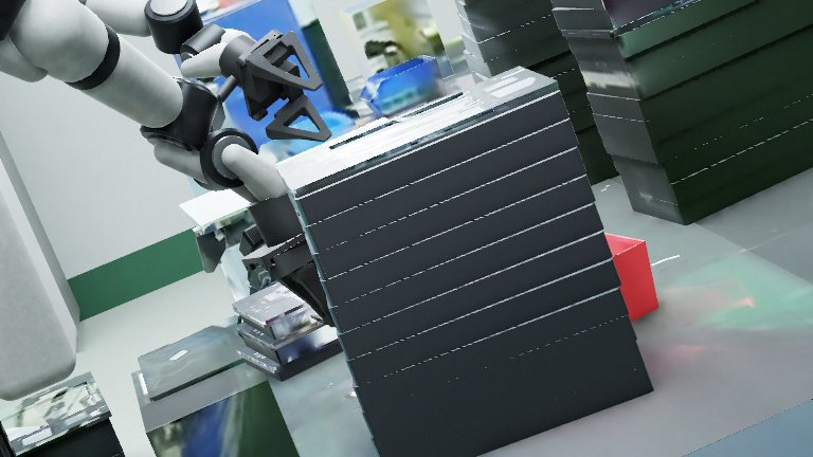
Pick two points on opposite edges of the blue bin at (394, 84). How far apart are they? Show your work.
Actual span ≈ 14.7 cm
Opposite edges: (365, 104), (440, 72)
Span in pixels = √((440 − 365)² + (104 − 72)²) = 82 px
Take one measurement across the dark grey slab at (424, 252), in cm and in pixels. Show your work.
Actual span ≈ 24.7 cm
Opposite edges: (324, 289), (592, 192)
Span in pixels = √((592 − 324)² + (289 − 192)²) = 285 px
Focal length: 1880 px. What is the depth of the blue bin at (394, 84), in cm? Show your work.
Depth = focal length × actual span ÷ span in pixels = 1880 × 14.7 ÷ 82 = 337.0 cm
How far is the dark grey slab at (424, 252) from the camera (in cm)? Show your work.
Depth = focal length × actual span ÷ span in pixels = 1880 × 24.7 ÷ 285 = 162.9 cm
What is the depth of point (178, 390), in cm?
244.4
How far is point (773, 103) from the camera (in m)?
2.097
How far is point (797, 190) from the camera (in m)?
2.053
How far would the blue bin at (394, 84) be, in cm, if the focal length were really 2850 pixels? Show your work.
Depth = focal length × actual span ÷ span in pixels = 2850 × 14.7 ÷ 82 = 510.9 cm
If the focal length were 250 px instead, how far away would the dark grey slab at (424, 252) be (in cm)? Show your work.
Depth = focal length × actual span ÷ span in pixels = 250 × 24.7 ÷ 285 = 21.7 cm
